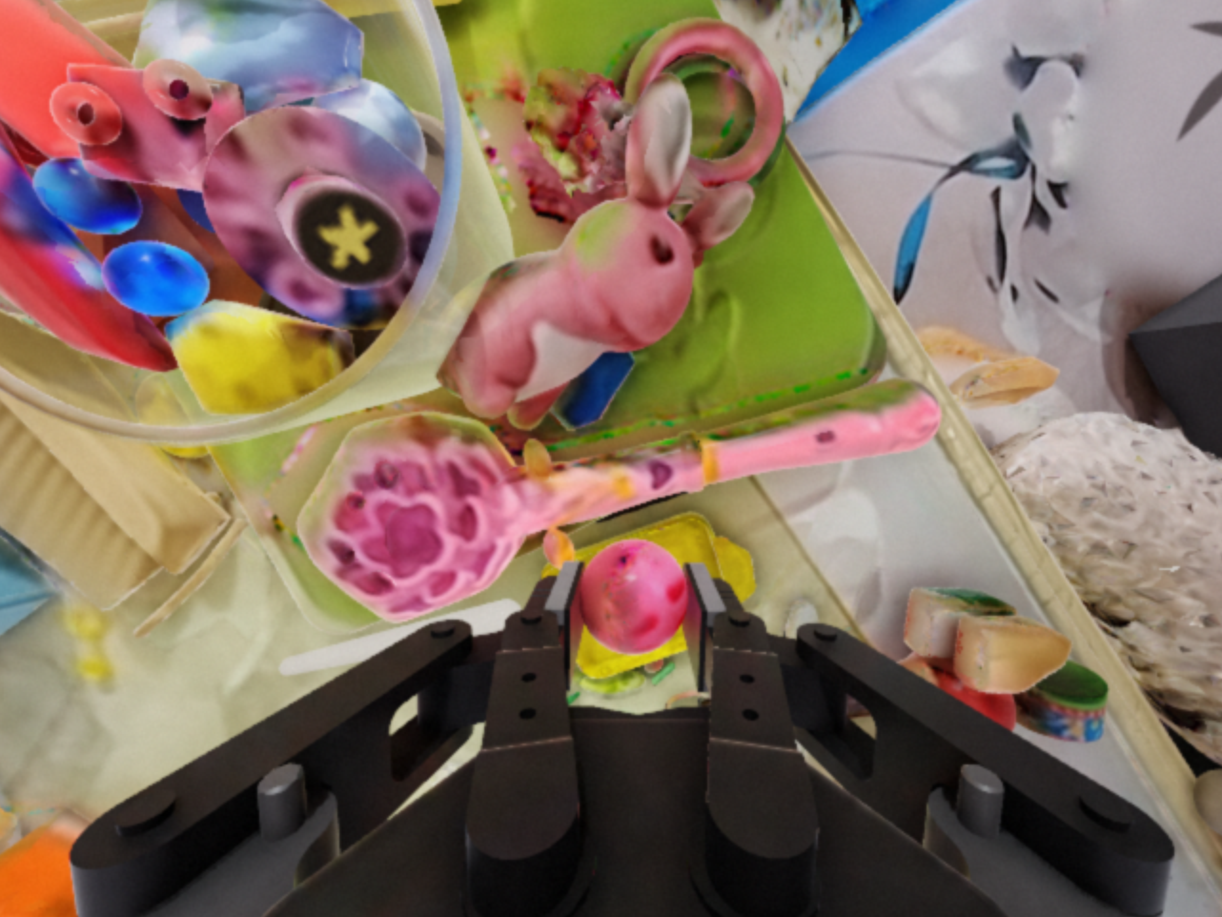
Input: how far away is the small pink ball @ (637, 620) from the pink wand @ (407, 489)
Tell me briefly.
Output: It comes to 4.4 inches.
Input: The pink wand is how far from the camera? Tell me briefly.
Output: About 7.2 inches.
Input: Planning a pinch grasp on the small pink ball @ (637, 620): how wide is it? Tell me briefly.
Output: I'd estimate 1.2 inches.
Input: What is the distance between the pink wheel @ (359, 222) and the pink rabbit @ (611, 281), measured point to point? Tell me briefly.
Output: Close to 2.7 inches.
